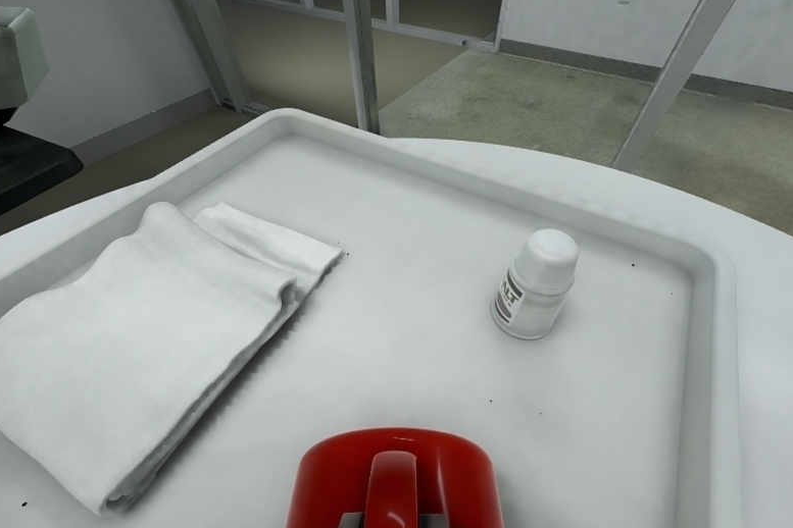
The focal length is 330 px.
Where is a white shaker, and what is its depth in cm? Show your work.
Location: (513, 306)
Edges: (507, 269), (565, 298)
Size in pixels = sqrt((565 - 507)**2 + (298 - 269)**2) = 65 px
True size ~ 3.7 cm
Depth = focal length * true size / size in pixels = 330 * 3.7 / 65 = 18.8 cm
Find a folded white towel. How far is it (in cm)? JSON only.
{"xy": [111, 387], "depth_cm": 17.9}
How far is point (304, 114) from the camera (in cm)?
36.3
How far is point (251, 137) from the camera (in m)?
0.348
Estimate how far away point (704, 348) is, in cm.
20.0
